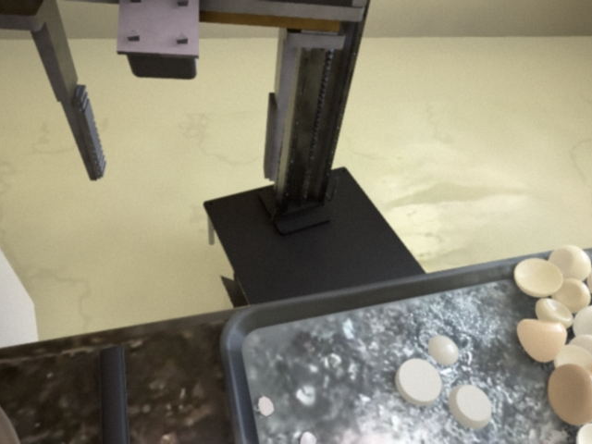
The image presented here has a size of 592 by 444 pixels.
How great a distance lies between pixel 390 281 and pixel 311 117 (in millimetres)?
734

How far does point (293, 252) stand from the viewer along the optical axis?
1.274m

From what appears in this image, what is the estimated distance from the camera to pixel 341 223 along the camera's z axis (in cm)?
136.7

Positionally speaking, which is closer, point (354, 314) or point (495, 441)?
point (495, 441)

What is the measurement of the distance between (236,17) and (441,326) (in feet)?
1.176

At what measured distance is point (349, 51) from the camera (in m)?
0.985

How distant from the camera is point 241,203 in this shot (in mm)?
1373

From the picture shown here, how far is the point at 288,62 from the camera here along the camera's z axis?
0.214 meters

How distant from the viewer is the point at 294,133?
1.081 m

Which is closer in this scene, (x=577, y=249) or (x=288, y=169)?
(x=577, y=249)

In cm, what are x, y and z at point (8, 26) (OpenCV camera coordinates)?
(-11.2, -7.6, 18.0)

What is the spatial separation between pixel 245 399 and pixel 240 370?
2.5 cm

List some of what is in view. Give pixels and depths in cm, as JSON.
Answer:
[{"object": "knife", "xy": [118, 420], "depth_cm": 35.1}, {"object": "cream cup", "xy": [535, 281], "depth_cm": 47.4}, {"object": "tan rounded dome", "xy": [585, 395], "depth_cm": 37.1}]

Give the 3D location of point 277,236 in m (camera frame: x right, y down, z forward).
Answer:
(-0.052, 0.041, 1.307)

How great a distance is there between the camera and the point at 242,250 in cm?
126.0

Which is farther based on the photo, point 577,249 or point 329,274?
point 329,274

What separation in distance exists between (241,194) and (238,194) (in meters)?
0.011

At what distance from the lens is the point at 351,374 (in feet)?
1.315
